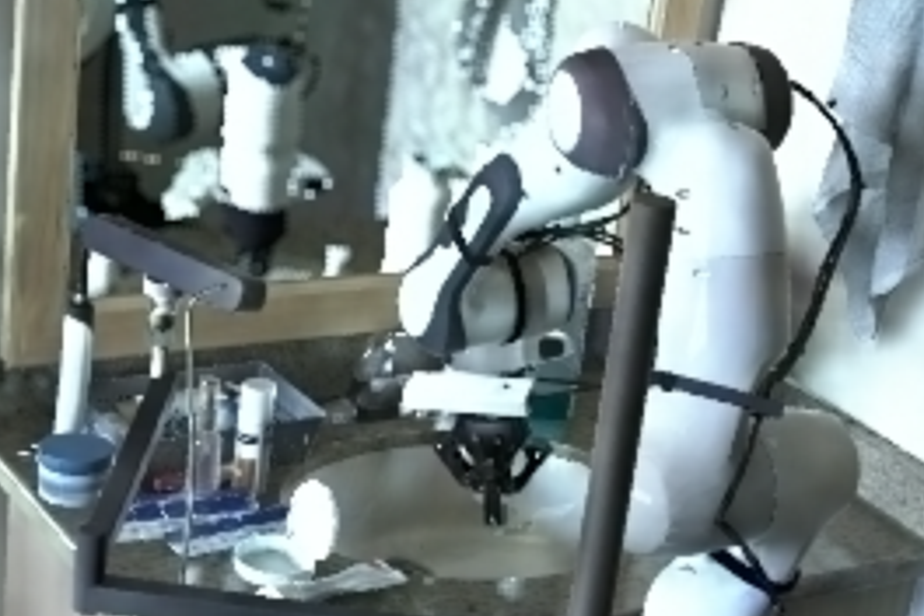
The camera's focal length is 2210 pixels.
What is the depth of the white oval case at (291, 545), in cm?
213.0
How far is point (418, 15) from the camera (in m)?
2.434
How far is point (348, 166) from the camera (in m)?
2.460
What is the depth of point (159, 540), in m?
2.177
